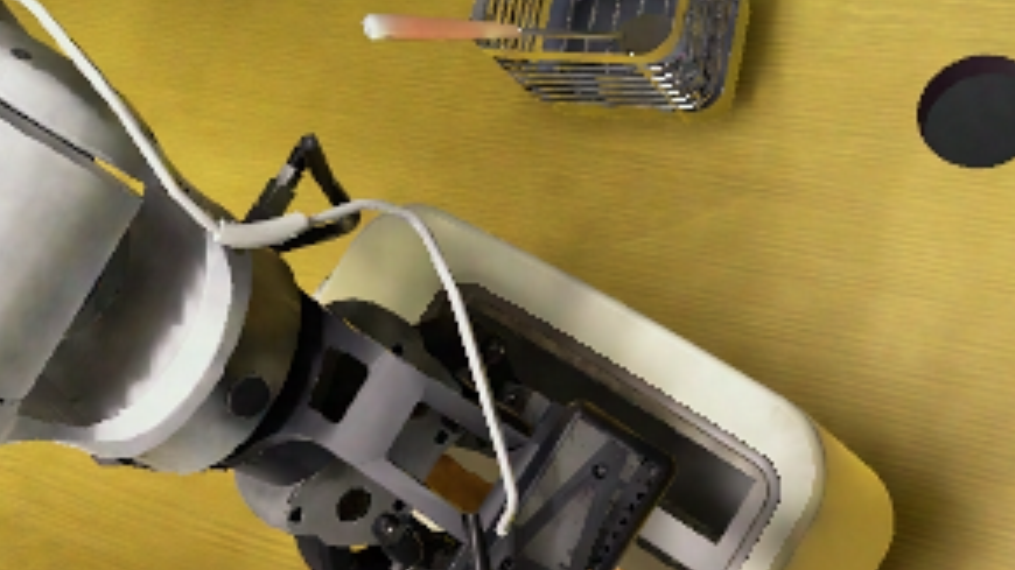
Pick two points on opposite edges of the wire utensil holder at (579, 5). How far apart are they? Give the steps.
Physical size ≈ 13.9 cm
Edges: (472, 12), (749, 12)
Apparent size = 749 − 472 = 277 px
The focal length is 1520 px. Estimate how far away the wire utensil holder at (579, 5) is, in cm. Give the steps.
Distance from the camera = focal length × physical size ÷ apparent size = 1520 × 13.9 ÷ 277 = 76.3 cm
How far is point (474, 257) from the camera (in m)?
0.617
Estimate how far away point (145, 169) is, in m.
0.398
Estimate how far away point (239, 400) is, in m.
0.422
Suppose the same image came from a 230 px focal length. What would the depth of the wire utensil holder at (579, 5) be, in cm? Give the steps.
Distance from the camera = focal length × physical size ÷ apparent size = 230 × 13.9 ÷ 277 = 11.5 cm
